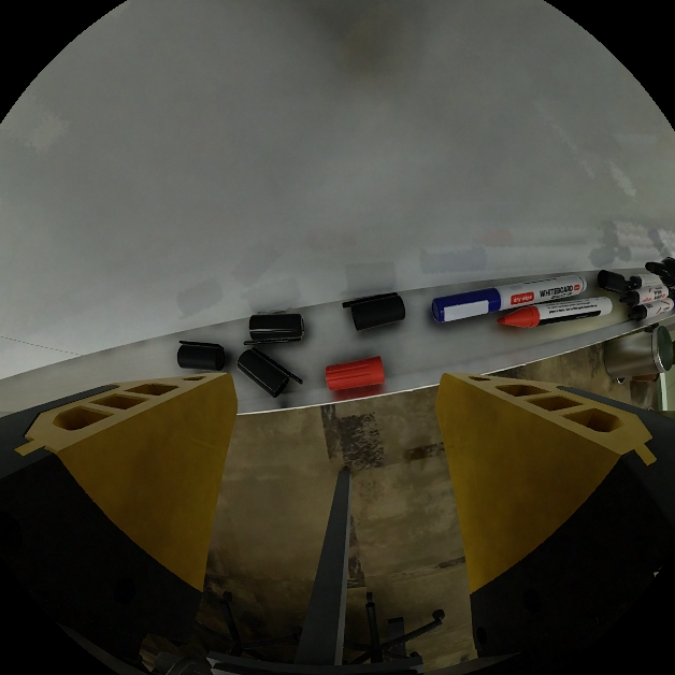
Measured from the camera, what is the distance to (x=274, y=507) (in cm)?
89.7

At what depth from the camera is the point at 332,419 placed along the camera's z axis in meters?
0.953

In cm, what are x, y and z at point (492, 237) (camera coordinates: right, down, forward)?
(7.2, -4.7, 10.8)

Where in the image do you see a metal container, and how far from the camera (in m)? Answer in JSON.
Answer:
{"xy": [640, 349], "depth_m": 0.661}

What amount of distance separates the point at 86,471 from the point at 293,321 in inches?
5.42

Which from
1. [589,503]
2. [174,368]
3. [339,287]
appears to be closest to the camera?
[589,503]

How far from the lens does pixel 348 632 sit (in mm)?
742

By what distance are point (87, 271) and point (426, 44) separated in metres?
0.128

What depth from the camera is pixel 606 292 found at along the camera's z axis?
0.537 ft

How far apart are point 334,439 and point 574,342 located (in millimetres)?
885

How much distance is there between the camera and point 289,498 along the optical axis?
0.903m

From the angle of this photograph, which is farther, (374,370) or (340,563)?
(340,563)

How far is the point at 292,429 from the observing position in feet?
3.130

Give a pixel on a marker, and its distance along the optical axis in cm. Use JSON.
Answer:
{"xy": [535, 319], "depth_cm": 15.1}

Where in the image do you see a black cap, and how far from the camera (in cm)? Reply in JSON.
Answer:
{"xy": [213, 358], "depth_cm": 15.7}

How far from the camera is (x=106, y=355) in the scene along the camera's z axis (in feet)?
0.591

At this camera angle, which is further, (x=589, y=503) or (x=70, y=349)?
(x=70, y=349)

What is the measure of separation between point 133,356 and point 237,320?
9.9 cm

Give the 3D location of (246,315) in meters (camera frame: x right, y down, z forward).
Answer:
(-0.058, -0.014, 0.168)

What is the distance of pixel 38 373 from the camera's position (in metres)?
0.185
